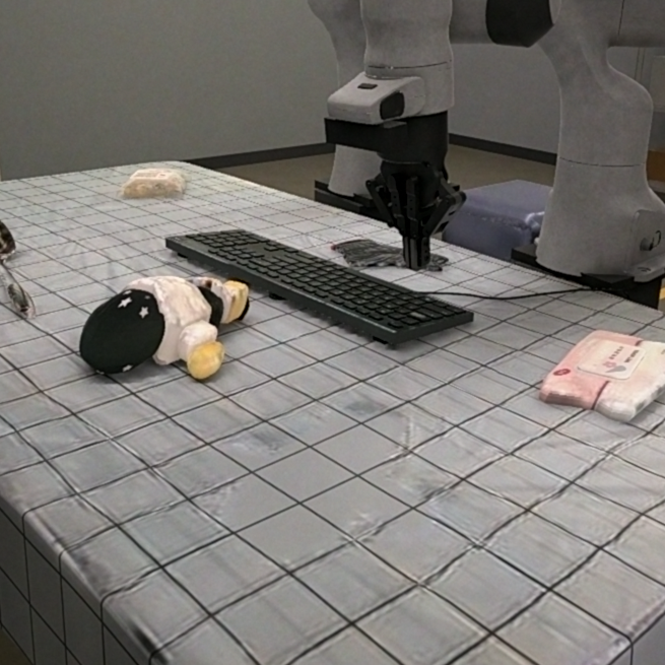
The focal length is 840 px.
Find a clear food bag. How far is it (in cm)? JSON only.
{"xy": [140, 183], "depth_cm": 143.0}
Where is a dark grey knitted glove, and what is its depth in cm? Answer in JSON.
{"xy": [361, 253], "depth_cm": 113.7}
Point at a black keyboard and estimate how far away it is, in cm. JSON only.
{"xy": [267, 262], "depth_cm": 105.1}
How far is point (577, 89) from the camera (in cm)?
102.3
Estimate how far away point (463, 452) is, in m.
0.676
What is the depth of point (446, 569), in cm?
54.1
